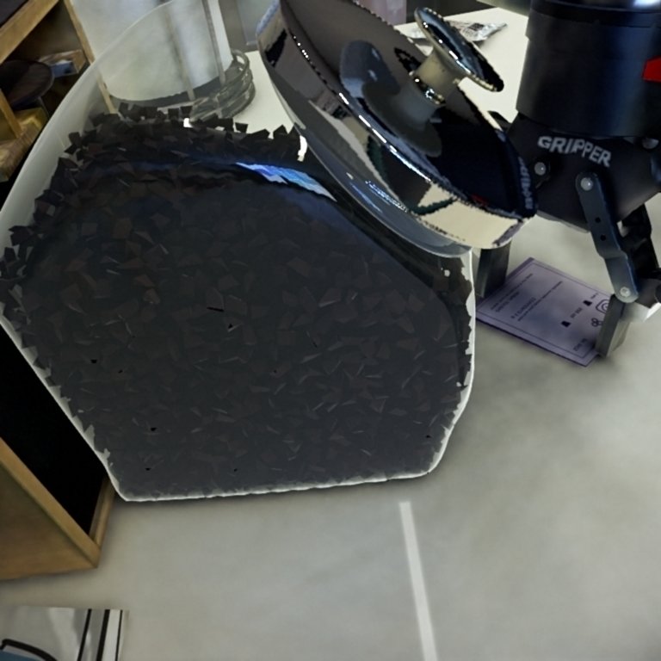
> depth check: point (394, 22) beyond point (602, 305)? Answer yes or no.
Yes
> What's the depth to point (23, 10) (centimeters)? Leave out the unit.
29.7
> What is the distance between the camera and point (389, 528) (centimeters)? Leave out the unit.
28.1
